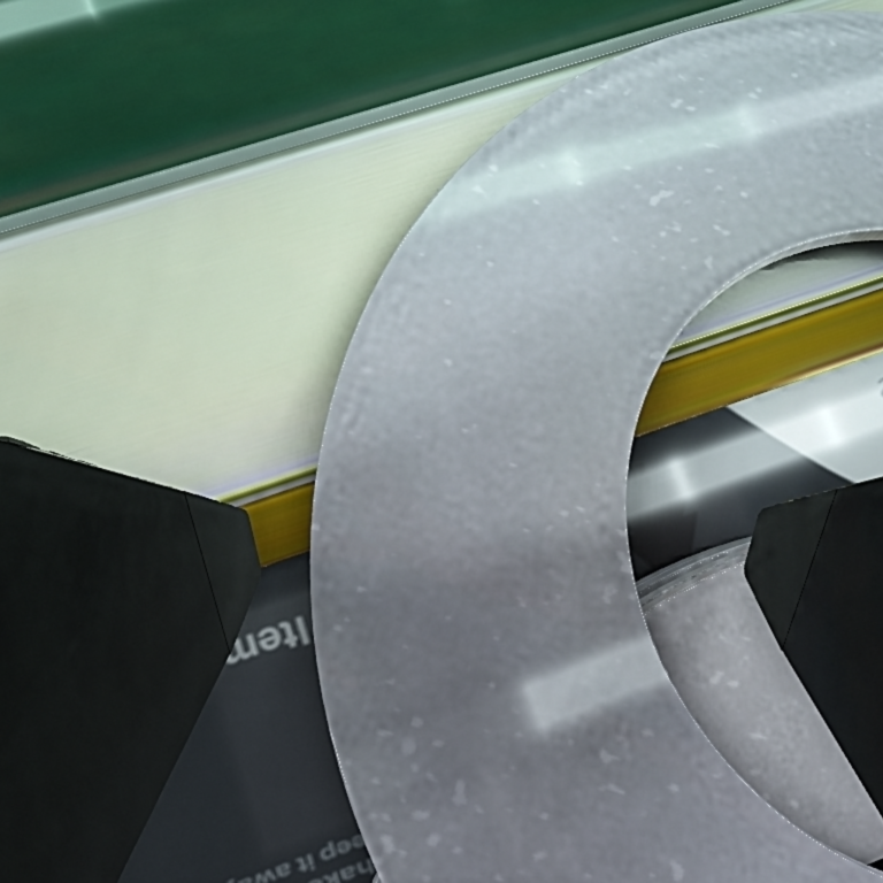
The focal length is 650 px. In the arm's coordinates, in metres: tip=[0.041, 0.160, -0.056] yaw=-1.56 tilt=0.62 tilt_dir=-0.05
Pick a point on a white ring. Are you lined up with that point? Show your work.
White ring: pixel (460, 516)
Going straight down, the gripper lands at: (496, 497)
Error right in the picture ≈ -0.006 m
Error up in the picture ≈ -0.002 m
Picture right, in the arm's axes = (cos(yaw), sin(yaw)) = (cos(-1.56), sin(-1.56)) = (0.011, -1.000)
Picture up, in the arm's axes = (-sin(yaw), cos(yaw)) = (1.000, 0.011)
Move = error right · picture right + error up · picture up = -0.006 · (0.011, -1.000) + (-0.002) · (1.000, 0.011) = (-0.002, 0.006) m
New position = tip + move = (0.041, 0.160) + (-0.002, 0.006) = (0.039, 0.166) m
Length of the move = √((-0.002)² + 0.006²) = 0.006 m
Lined up (within 0.02 m)? 0.006 < 0.02, so yes
